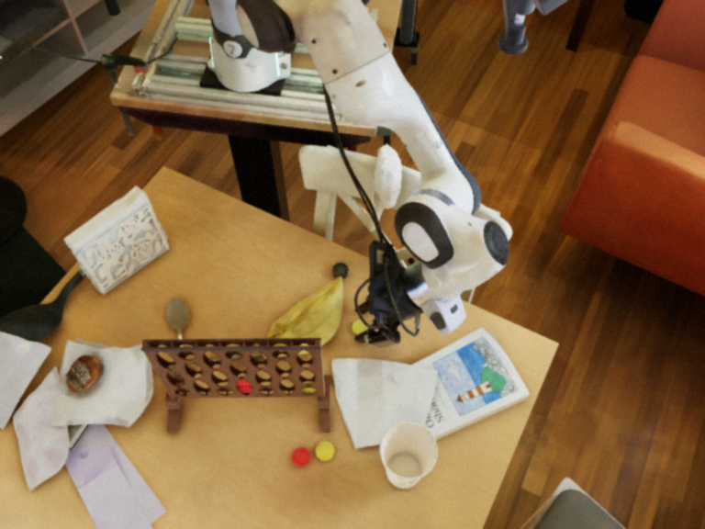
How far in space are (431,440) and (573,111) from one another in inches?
75.66

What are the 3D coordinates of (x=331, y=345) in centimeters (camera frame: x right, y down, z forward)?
(-3.8, 15.0, 126.9)

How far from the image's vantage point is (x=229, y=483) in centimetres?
113.3

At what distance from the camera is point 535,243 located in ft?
7.533

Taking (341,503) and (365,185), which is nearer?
(341,503)

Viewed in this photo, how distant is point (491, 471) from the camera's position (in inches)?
45.08

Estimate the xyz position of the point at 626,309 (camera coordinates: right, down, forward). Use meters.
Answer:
(0.864, 0.140, 2.164)

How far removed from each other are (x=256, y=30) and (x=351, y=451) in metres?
0.692

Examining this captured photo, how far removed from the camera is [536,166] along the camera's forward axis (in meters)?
2.478

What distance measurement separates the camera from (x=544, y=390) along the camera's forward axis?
2.015 m

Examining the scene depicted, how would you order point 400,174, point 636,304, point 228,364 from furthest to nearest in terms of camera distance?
point 636,304
point 400,174
point 228,364

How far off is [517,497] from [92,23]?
2.260 metres

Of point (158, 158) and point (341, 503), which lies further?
point (158, 158)

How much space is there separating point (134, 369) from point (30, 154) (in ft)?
5.436

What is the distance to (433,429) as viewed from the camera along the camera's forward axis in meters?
1.159

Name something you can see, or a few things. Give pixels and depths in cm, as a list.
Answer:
- white tissue (379, 395): 119.4 cm
- flat napkin (50, 455): 113.5 cm
- book (488, 377): 120.6 cm
- brown game rack (214, 389): 113.2 cm
- black utensil (29, 318): 127.0 cm
- white cup (402, 467): 114.1 cm

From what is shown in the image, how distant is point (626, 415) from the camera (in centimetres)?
197.5

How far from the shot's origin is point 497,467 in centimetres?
114.9
